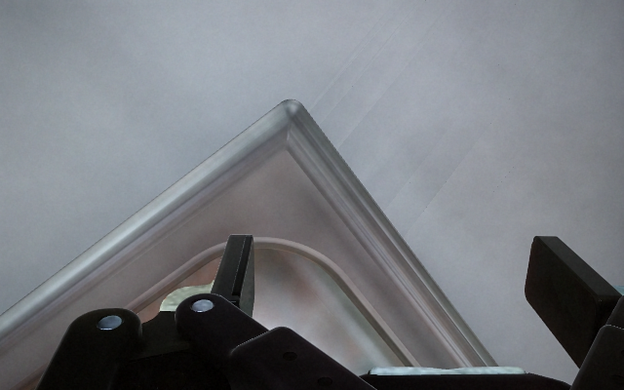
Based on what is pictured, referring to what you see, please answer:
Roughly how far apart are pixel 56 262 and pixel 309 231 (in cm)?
12.2

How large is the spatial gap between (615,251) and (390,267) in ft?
0.361

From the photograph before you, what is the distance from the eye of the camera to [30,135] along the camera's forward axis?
23.4 centimetres

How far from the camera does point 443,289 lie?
0.264 metres

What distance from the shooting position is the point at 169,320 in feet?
0.392

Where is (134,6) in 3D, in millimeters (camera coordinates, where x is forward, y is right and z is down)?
(218, -73, -77)

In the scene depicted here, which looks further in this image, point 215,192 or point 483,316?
point 483,316

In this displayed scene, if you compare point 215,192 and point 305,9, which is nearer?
point 305,9

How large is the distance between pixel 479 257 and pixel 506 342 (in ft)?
0.171

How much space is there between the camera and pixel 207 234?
0.818ft

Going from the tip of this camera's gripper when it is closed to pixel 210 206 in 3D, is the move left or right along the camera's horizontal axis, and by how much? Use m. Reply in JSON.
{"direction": "left", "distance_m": 0.070}

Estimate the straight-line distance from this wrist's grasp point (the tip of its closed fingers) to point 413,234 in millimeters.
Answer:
83

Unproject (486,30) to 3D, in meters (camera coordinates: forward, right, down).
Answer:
(0.224, 0.073, -0.069)

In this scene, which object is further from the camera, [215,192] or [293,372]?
[215,192]

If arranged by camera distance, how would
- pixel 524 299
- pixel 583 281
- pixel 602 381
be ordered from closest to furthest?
pixel 602 381 → pixel 583 281 → pixel 524 299

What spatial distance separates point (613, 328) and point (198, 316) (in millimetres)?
81

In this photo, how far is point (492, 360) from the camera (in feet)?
0.910

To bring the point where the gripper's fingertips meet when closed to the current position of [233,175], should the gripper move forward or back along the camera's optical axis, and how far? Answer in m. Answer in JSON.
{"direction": "forward", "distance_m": 0.065}

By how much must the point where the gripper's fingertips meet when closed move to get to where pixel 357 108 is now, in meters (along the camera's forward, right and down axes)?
(0.059, -0.004, -0.055)

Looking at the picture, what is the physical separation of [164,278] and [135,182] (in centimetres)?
4.9

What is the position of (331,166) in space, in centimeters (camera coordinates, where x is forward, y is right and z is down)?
(23.9, 0.9, -1.3)

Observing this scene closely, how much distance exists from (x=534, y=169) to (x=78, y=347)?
0.209m

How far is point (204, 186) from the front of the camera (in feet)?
0.789

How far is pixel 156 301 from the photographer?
387 millimetres

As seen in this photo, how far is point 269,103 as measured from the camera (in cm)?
23.2

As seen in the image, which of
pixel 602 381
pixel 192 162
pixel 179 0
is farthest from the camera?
pixel 192 162

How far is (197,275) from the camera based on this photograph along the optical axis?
382 mm
